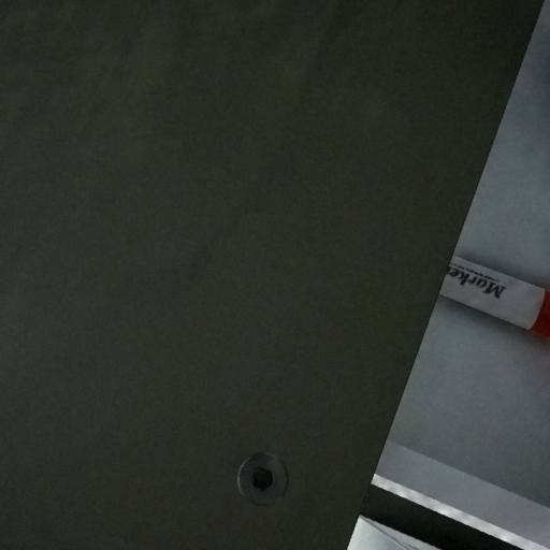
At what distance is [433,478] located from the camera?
0.588 feet

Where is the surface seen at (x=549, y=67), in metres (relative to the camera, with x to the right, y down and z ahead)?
(0.148, -0.112, 0.349)

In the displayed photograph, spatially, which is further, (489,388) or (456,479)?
(489,388)

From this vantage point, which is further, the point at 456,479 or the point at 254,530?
the point at 456,479

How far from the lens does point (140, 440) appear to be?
117 mm

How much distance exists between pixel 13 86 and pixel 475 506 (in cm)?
15.7

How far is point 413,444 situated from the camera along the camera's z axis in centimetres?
29.5

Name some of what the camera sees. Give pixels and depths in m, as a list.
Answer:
- marker (498, 289): 0.297 m

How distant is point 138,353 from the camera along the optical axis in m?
0.12

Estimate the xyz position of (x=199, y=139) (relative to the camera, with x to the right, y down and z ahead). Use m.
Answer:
(-0.016, -0.028, 0.134)

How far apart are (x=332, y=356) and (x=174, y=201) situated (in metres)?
0.04

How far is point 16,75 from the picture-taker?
0.458 feet

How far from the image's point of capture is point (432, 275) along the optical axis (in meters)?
0.12

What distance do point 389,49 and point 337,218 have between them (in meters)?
0.04

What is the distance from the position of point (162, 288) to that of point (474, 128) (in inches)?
2.82

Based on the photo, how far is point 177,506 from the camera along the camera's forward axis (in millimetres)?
114

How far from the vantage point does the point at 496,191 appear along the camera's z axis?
12.95 inches

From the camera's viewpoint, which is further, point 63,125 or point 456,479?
point 456,479
